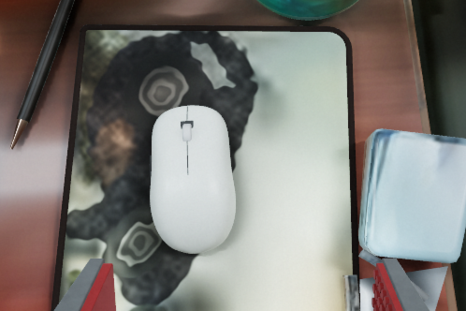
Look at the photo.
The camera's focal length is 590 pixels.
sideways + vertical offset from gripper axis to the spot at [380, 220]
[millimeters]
To line the gripper up with the spot at [380, 220] in its own frame, it should move 85 mm to the right and 58 mm down.

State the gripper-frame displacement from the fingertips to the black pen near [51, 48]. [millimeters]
147 mm to the left, 39 mm up and 256 mm forward in the gripper frame.

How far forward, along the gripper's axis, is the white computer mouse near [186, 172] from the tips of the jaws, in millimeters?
182 mm or so.

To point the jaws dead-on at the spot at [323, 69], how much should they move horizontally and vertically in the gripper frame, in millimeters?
Move the gripper 57 mm to the right and 23 mm up.

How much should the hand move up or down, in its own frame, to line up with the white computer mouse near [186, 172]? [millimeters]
For the arm to point straight at the white computer mouse near [186, 172], its up/down shift in gripper coordinates is 33 mm down.

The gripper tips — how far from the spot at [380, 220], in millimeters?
approx 192 mm

